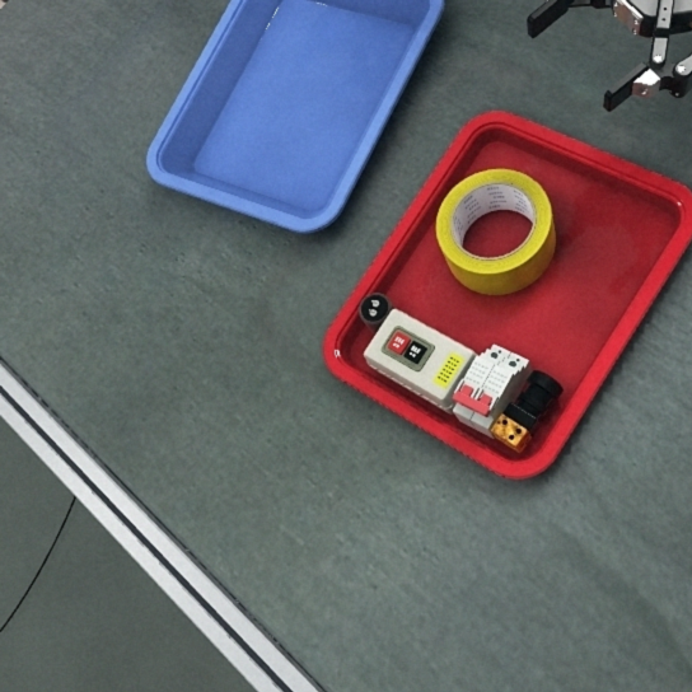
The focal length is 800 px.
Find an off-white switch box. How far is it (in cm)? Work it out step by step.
Pixel: (439, 373)
Edge pixels: (405, 387), (438, 332)
Size in the image = √((438 − 405)² + (387 − 332)²) = 64 px
Physical size ≈ 6.1 cm
Distance from the camera = focal length × physical size / size in the image = 800 × 6.1 / 64 = 76.2 cm
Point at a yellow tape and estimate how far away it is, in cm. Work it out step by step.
Pixel: (478, 202)
Edge pixels: (477, 173), (517, 291)
Size in the image = √((517 − 477)² + (291 − 173)²) = 125 px
Physical size ≈ 11.9 cm
Distance from the camera = focal length × physical size / size in the image = 800 × 11.9 / 125 = 76.2 cm
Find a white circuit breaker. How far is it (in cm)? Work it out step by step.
Pixel: (506, 382)
Edge pixels: (468, 425), (509, 351)
Size in the image = √((509 − 468)² + (425 − 351)²) = 85 px
Physical size ≈ 7.9 cm
Distance from the camera = focal length × physical size / size in the image = 800 × 7.9 / 85 = 74.4 cm
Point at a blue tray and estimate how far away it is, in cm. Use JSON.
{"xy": [272, 145], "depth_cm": 89.9}
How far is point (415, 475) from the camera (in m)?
0.758
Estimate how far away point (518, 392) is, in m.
0.744
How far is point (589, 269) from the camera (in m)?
0.767
